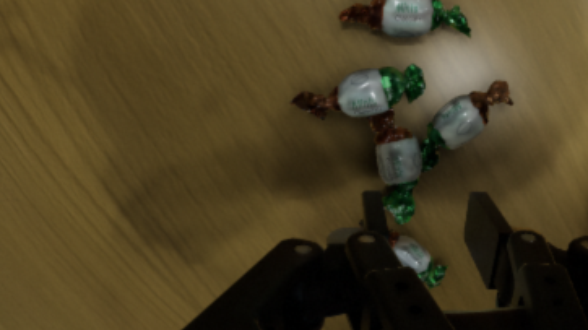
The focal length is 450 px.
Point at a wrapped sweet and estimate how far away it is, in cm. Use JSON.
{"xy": [470, 112], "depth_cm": 19.7}
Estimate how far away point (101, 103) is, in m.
0.210
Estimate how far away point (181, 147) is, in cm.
21.8
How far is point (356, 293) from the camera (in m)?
0.122
